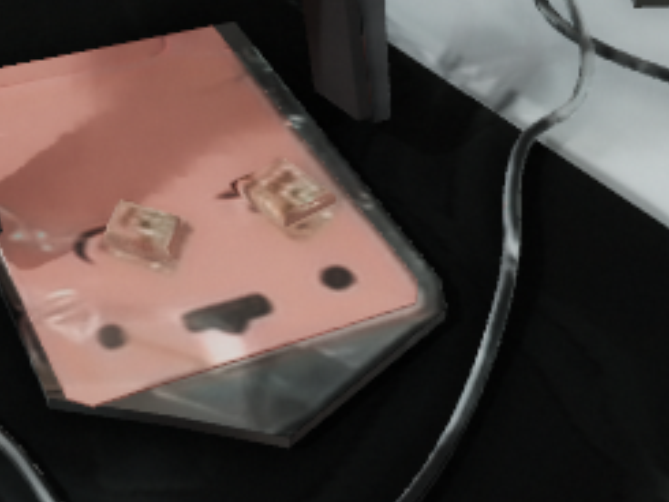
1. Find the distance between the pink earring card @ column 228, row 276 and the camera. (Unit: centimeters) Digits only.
29.4
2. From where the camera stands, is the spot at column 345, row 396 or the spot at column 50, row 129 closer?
spot at column 345, row 396
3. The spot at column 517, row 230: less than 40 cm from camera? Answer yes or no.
Yes
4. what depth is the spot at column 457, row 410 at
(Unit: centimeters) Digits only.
27.6
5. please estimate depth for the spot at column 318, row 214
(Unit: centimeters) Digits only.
30.7
